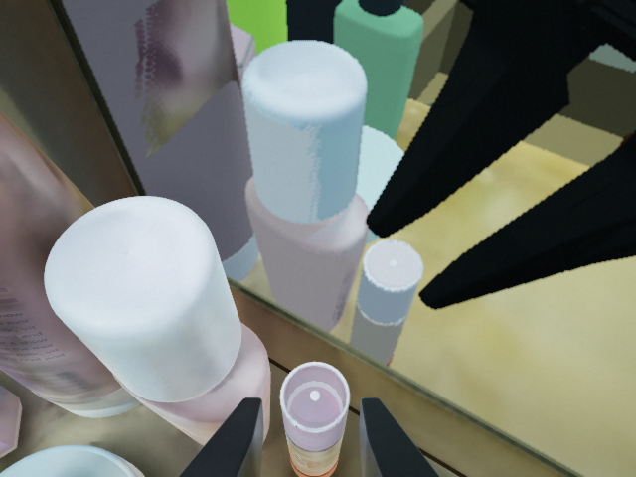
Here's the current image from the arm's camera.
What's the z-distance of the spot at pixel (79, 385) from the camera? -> 5.6 in
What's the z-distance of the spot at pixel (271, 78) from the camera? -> 2.8 in
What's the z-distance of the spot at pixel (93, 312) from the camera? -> 2.9 in
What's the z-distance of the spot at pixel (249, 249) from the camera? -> 4.8 in
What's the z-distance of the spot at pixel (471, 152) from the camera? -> 2.4 in
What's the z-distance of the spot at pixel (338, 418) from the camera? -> 4.2 in
